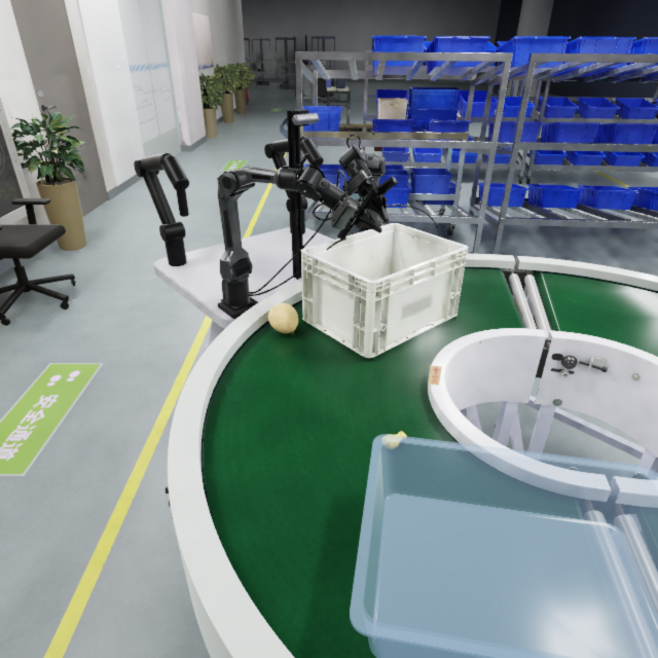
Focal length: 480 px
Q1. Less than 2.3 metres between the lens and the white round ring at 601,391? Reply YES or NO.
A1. YES

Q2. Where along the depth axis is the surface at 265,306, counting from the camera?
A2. 1.49 metres

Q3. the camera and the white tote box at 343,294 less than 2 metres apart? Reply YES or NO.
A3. YES

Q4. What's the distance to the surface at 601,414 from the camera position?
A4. 1.39 metres

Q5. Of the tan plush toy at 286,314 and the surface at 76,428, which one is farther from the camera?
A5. the surface at 76,428

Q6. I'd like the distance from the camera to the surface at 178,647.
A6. 1.43 metres

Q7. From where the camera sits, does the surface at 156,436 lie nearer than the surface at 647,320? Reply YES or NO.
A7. NO

